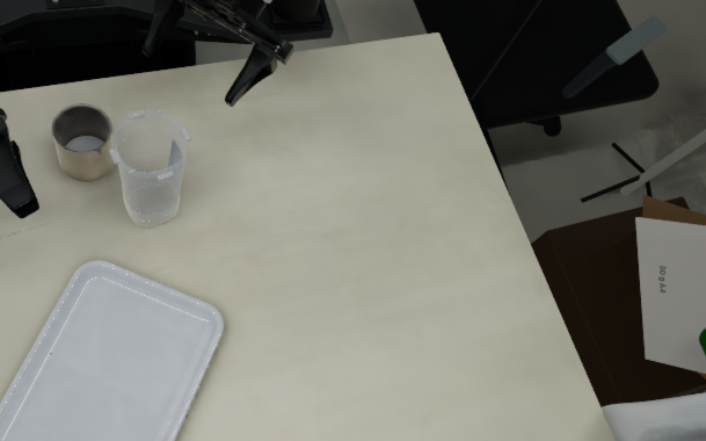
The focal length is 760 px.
From where this photo was taken, how far away is the clear plastic jug @ [161, 143]? approx. 925 mm
How far from the camera would you say the metal cup @ [75, 132] is? approx. 988 mm
Say the depth of the point at [419, 192]. approx. 1098 mm
Quick check: how far is the metal cup @ [75, 132] from the clear plastic jug @ [161, 143]? approx. 144 mm
Let me check the distance from the point at [327, 208] to the point at [29, 91]. approx. 430 mm
Measure how far the point at [81, 363] and the point at [419, 192] are from each other. approx. 509 mm
